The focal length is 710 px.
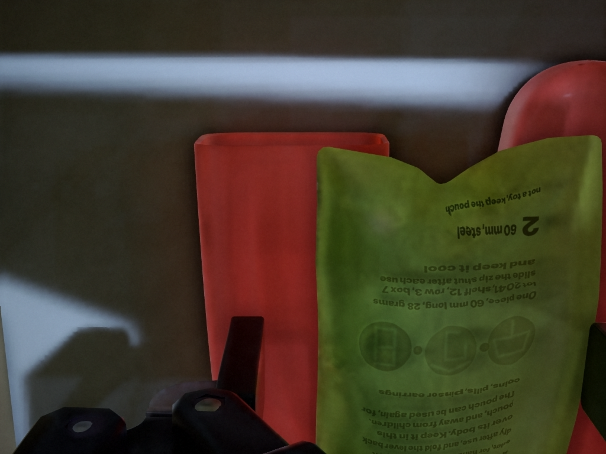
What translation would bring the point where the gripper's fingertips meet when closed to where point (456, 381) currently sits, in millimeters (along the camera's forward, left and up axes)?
(-23, -4, -4)

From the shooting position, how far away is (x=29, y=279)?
18.4 centimetres

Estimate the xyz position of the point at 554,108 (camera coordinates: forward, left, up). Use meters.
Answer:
(0.153, -0.054, 0.025)

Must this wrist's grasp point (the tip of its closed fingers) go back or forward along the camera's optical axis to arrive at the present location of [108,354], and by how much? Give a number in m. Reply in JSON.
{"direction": "forward", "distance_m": 0.022}

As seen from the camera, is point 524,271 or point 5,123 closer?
point 524,271

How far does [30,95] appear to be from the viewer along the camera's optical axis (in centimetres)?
17.1

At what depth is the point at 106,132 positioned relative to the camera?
0.569ft

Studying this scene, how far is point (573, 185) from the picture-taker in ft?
0.475

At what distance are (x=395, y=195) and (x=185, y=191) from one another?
2.38 inches

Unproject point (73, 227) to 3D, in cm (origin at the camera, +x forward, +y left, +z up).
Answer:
(18.0, 5.8, 0.0)

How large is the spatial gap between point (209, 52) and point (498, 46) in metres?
0.068

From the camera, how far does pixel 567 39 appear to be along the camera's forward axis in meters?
0.166

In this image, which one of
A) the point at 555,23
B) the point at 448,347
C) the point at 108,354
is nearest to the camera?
the point at 448,347

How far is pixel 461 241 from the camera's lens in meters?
0.141

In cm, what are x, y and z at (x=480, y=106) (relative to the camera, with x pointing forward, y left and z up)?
(17.1, -4.2, 2.9)

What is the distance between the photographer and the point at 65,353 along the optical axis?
190 mm

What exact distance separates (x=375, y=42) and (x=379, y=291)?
0.202 feet

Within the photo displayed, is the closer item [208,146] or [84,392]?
[208,146]

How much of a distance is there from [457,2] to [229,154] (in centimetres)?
6.4

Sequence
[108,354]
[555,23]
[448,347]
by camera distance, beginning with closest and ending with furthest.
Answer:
[448,347] → [555,23] → [108,354]

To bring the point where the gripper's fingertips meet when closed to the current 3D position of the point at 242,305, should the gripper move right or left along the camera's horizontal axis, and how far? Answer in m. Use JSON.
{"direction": "left", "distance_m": 0.041}

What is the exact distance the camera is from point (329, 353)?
0.496ft

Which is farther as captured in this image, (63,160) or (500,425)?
(63,160)

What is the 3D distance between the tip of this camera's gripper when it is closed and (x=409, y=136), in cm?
5.0

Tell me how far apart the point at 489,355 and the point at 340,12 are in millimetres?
84

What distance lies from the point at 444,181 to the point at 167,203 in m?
0.069

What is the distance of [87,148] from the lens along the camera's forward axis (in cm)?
17.5
